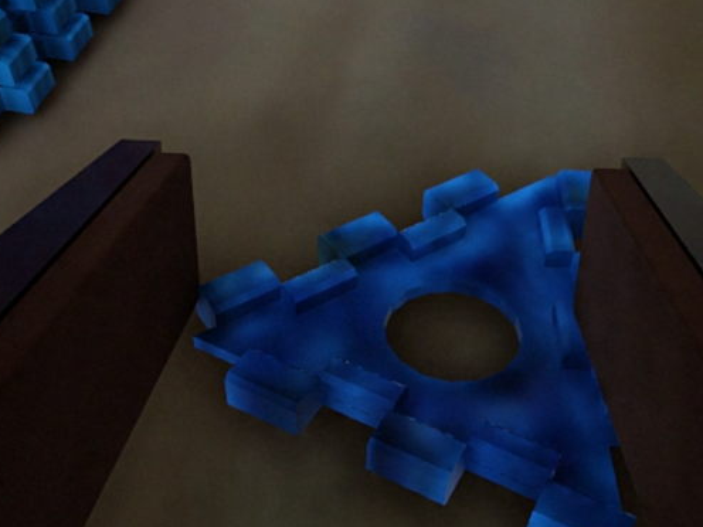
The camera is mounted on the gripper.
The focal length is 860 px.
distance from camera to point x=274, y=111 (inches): 5
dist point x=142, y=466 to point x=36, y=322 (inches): 2
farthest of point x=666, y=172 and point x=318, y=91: point x=318, y=91
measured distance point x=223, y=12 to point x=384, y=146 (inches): 2
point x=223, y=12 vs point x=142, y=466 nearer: point x=142, y=466
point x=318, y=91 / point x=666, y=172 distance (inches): 3
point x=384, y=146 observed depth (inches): 5
